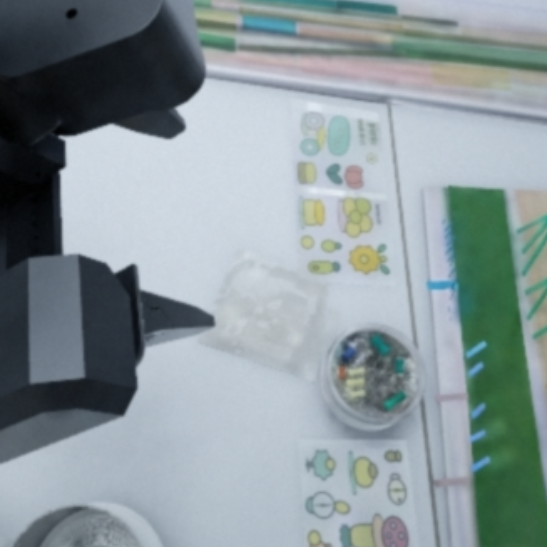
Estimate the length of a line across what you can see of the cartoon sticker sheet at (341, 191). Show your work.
Physical size ≈ 6.7 cm
Edges: (294, 194), (386, 190)
Size in the image = √((386 - 294)² + (194 - 190)²) = 92 px
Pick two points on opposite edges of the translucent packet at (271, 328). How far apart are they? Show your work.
Physical size ≈ 6.8 cm
Edges: (257, 362), (296, 271)
Size in the image = √((296 - 257)² + (362 - 271)²) = 99 px
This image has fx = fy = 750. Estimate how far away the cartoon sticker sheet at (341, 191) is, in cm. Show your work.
Distance = focal length · physical size / size in the image = 750 · 6.7 / 92 = 54.6 cm
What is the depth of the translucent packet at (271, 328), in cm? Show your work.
Distance = focal length · physical size / size in the image = 750 · 6.8 / 99 = 51.5 cm
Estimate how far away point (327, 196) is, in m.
0.543
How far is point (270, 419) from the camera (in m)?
0.476
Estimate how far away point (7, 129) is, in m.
0.195
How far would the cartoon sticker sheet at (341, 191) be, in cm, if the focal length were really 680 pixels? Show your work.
Distance = focal length · physical size / size in the image = 680 · 6.7 / 92 = 49.5 cm
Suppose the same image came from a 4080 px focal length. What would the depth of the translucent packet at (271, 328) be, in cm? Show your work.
Distance = focal length · physical size / size in the image = 4080 · 6.8 / 99 = 280.2 cm
